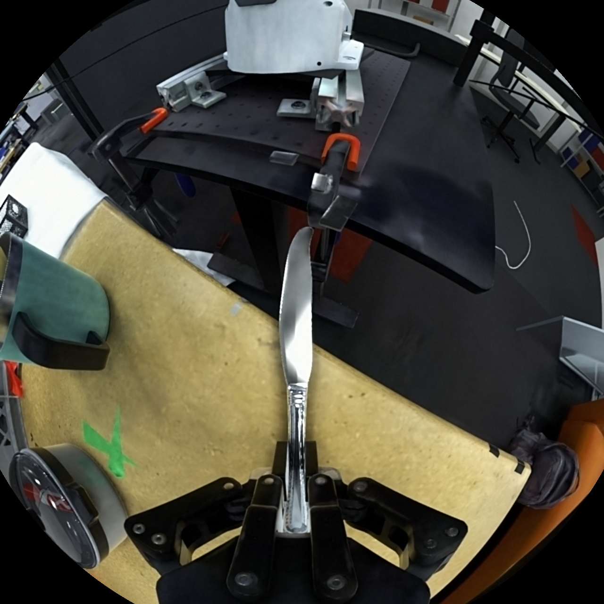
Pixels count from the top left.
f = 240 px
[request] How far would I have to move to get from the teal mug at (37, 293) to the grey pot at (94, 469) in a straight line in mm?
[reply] 161mm.
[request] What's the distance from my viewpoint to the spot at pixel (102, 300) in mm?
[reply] 154mm.
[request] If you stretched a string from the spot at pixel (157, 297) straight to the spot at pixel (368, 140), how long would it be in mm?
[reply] 245mm.
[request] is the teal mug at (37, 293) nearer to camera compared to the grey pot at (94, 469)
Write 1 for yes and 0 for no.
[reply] 1
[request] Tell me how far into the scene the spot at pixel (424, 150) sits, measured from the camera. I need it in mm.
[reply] 215mm.
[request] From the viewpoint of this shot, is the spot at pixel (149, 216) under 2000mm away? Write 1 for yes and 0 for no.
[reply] 1
